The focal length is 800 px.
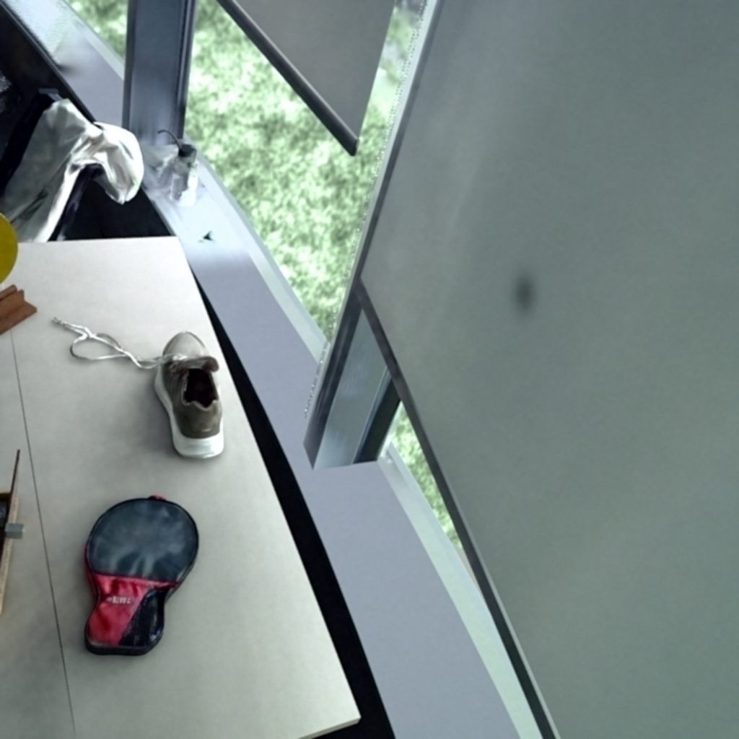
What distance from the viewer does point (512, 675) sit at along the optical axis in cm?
168.7

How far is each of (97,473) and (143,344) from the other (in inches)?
13.09

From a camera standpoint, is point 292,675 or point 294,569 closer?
point 292,675

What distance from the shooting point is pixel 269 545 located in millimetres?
1360

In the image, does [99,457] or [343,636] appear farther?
[343,636]

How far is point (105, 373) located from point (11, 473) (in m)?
0.278

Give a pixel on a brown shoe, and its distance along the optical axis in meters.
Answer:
(196,397), 1.514 meters

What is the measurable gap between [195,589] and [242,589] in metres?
0.074

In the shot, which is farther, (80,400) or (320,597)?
(320,597)

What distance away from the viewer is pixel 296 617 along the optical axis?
1279 mm

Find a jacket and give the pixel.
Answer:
(41,184)

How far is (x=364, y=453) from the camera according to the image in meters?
1.966

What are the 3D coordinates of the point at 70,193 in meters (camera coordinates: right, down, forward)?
(-0.729, -0.428, 1.960)

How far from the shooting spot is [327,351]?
225.0 centimetres

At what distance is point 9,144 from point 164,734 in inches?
65.78

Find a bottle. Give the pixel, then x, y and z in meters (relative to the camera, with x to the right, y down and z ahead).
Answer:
(178, 190), at (-0.596, -0.560, 2.511)

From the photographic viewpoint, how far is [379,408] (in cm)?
185.1

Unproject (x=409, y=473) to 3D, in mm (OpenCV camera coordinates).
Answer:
(100, 261, 2008)

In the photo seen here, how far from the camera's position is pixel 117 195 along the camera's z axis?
210.5cm

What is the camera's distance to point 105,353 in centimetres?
157.4
